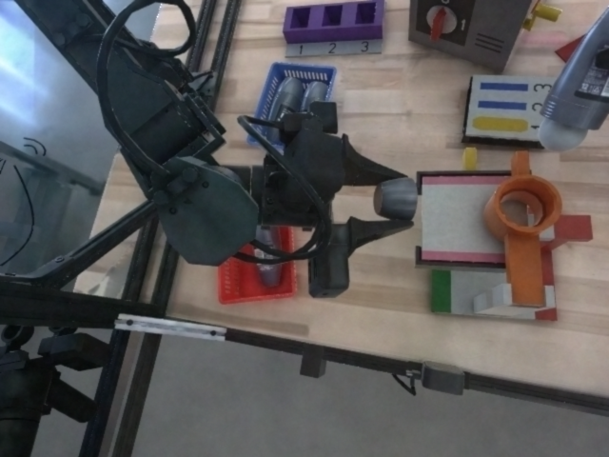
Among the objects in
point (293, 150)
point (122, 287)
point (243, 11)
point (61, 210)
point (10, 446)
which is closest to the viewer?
point (293, 150)

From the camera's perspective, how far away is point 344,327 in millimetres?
542

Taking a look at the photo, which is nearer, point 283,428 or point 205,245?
point 205,245

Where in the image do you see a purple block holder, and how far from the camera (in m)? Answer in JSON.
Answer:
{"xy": [356, 34], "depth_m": 0.654}

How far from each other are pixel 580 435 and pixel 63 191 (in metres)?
2.27

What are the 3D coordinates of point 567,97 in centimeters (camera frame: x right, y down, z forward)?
(19.7, -9.8, 28.1)

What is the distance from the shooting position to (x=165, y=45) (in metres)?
0.78

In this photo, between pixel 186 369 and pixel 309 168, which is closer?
pixel 309 168

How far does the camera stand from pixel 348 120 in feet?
2.08

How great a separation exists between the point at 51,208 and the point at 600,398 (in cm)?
211.9

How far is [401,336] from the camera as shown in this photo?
0.52m

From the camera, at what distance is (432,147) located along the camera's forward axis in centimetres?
58.6

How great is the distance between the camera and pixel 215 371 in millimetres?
1419

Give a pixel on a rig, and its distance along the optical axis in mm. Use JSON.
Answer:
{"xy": [526, 293], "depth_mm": 360}

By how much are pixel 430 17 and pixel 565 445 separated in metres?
1.26

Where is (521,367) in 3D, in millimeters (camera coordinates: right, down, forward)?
(278, 177, 479)

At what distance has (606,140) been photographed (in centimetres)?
53.0

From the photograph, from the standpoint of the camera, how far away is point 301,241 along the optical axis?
59.3cm

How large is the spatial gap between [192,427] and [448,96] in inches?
54.48
